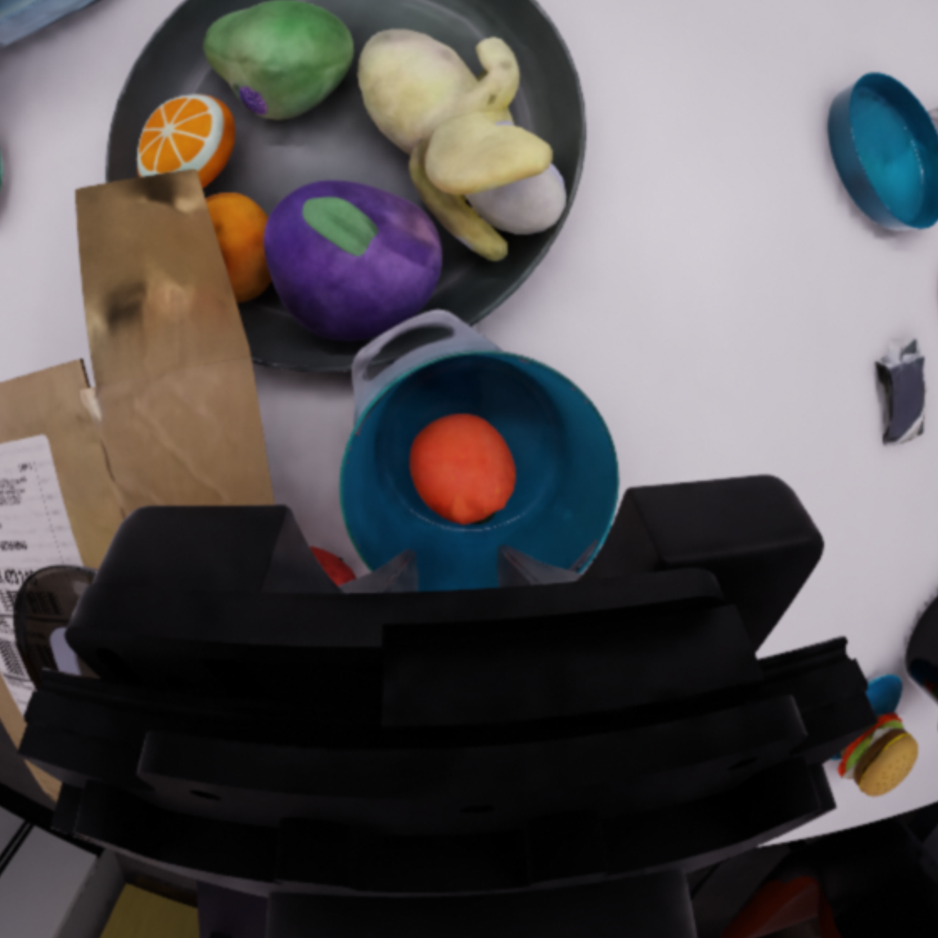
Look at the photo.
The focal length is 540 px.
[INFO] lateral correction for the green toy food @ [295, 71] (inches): left: 3
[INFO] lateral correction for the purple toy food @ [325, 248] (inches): left: 2
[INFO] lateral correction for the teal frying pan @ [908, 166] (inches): right: 14
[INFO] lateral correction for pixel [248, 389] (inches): left: 3
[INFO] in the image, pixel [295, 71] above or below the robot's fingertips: above
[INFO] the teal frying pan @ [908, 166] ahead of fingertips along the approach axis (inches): 8
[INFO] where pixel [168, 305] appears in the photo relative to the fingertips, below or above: above
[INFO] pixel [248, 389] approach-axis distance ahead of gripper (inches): 2
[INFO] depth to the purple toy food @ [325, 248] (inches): 8
